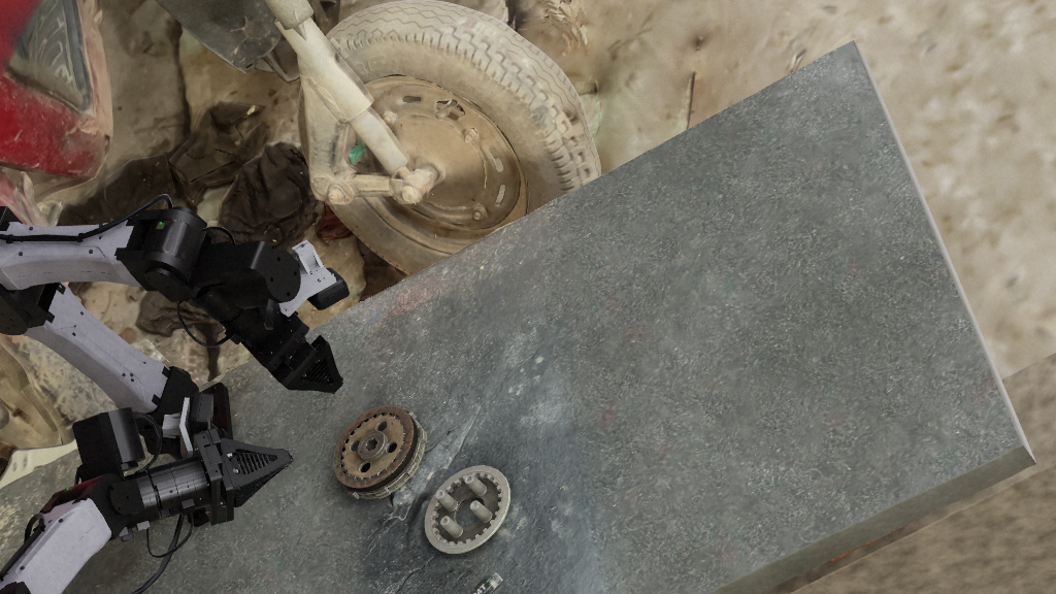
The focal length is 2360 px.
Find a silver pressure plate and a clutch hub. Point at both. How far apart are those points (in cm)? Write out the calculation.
Silver pressure plate: pixel (470, 480), depth ≈ 261.2 cm
Clutch hub: pixel (392, 433), depth ≈ 272.6 cm
Difference in the image plane ≈ 10.3 cm
Depth difference = 272.6 - 261.2 = 11.4 cm
Distance = √(difference in the image plane² + depth difference²) = √(10.3² + 11.4²) = 15.4 cm
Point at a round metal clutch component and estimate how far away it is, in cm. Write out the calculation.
Location: (393, 467)
Edges: (339, 480), (407, 413)
Span in the image = √((407 - 339)² + (480 - 413)²) = 95 px
Actual span ≈ 11.0 cm
Distance = focal length · actual span / span in the image = 2360 · 11.0 / 95 = 273.3 cm
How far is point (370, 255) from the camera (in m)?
3.381
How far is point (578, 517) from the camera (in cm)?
254.1
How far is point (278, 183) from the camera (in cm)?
355.9
